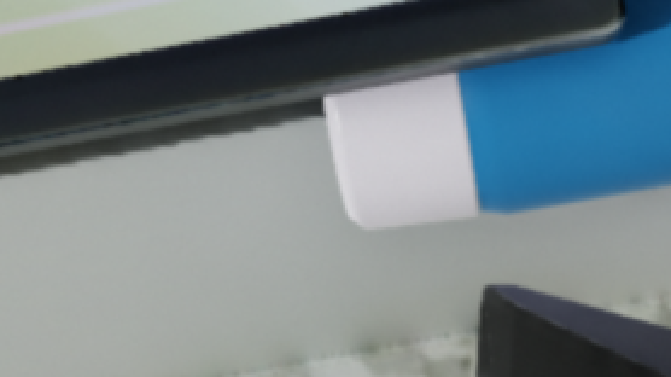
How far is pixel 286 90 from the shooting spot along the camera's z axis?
1.397ft

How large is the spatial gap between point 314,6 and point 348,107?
0.029 metres

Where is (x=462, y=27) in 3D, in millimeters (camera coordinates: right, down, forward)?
(33, -42, 422)

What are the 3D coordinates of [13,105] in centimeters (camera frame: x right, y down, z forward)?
(-8.7, -2.3, 43.4)

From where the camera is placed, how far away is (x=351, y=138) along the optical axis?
440 mm

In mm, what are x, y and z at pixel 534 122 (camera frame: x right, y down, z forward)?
(53, -18, 435)

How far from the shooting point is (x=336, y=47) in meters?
0.425

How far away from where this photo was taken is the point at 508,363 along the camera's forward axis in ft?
0.361

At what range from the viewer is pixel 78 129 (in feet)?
1.413

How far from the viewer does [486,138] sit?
0.437 metres

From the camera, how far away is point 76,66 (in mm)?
433

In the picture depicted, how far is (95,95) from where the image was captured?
0.431 meters

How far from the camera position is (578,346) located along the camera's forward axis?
0.090 metres
